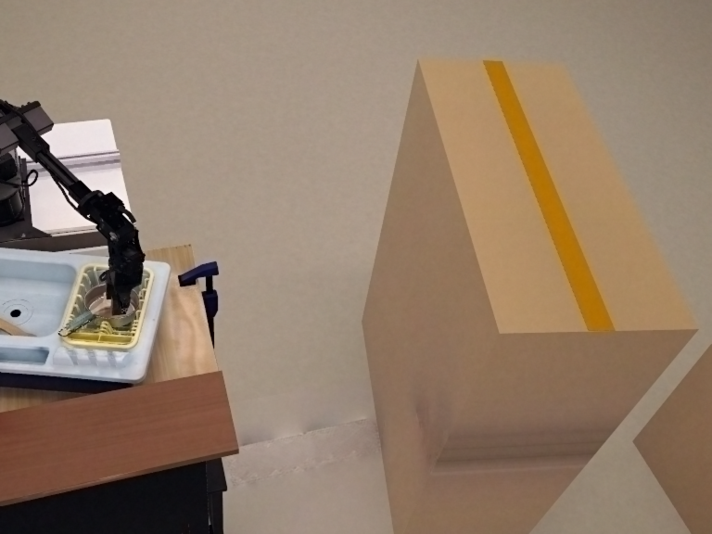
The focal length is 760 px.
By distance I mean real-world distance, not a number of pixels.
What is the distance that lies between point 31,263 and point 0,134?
278mm

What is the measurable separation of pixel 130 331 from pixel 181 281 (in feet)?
0.553

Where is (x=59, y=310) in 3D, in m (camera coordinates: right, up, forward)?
(-0.555, -0.081, 1.416)

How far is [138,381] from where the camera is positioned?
127.9cm

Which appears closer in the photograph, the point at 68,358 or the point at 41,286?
the point at 68,358

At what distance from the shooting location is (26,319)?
4.577 feet

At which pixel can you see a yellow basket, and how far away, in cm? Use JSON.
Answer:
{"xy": [123, 340], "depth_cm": 133.4}

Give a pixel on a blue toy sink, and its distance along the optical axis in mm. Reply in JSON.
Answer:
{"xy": [44, 277], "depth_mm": 1442}

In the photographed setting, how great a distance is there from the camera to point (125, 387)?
1306mm

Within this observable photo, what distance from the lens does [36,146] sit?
1.249 meters

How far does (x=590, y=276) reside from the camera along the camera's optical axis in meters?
1.341

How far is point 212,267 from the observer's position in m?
1.517

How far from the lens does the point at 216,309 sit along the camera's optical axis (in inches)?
63.56

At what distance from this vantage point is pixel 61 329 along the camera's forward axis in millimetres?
1307

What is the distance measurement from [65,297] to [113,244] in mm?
291

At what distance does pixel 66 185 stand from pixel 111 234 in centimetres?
12.2

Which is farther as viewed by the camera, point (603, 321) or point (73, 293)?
point (73, 293)

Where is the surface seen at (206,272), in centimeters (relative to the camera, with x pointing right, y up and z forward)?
(-30.1, -1.0, 151.8)

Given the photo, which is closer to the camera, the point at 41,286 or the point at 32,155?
the point at 32,155
